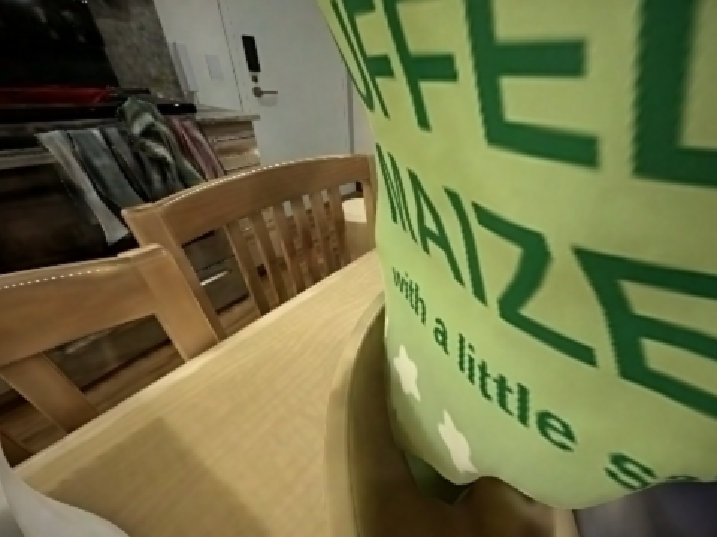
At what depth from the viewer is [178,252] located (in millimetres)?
404

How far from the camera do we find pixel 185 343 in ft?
1.051

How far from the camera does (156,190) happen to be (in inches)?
41.08

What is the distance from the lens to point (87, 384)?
1.246 metres

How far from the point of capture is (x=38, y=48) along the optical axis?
4.114 ft

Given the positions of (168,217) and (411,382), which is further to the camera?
(168,217)

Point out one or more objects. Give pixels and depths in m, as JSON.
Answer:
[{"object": "chair", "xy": [184, 223], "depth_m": 0.408}]

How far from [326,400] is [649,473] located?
237 millimetres

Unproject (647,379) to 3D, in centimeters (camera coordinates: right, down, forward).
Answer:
(6.5, 2.5, 5.1)

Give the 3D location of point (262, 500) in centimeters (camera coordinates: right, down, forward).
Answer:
(-6.1, 16.0, 20.5)

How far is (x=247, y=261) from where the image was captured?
50.8 centimetres

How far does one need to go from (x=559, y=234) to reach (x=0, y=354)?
0.373 meters

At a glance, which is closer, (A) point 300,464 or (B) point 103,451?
(A) point 300,464

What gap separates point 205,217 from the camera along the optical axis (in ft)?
1.418

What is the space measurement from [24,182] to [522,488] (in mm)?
1283

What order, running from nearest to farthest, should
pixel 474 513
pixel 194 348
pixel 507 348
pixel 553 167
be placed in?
pixel 553 167 → pixel 507 348 → pixel 474 513 → pixel 194 348

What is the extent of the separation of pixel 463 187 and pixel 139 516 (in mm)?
284

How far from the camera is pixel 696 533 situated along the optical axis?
8.2cm
